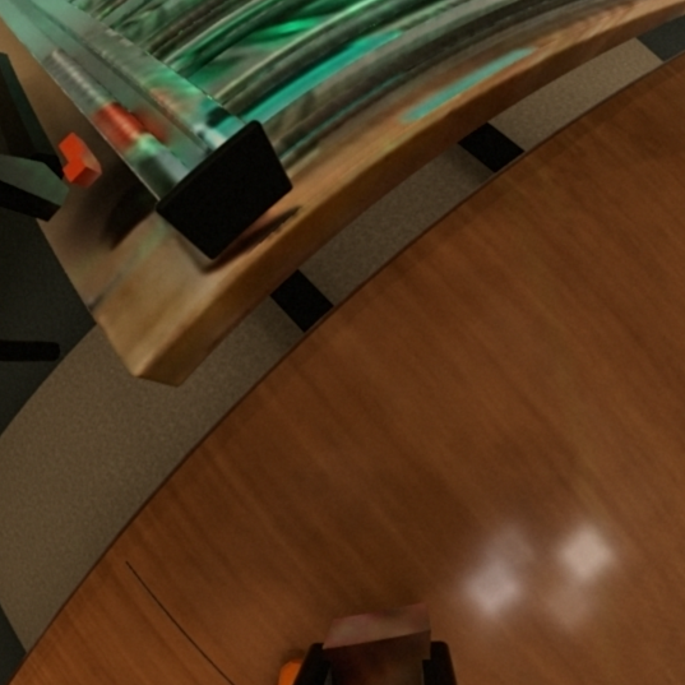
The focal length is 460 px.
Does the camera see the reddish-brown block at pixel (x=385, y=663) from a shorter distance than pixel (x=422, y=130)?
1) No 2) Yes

2

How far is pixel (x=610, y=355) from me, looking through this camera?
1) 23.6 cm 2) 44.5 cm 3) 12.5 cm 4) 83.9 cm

3

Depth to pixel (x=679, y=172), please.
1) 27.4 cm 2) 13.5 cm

2

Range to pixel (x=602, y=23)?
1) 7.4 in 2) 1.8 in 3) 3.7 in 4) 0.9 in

1

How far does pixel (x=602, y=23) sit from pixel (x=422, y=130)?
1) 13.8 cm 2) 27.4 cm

1

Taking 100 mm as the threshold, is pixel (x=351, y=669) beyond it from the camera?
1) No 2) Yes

1

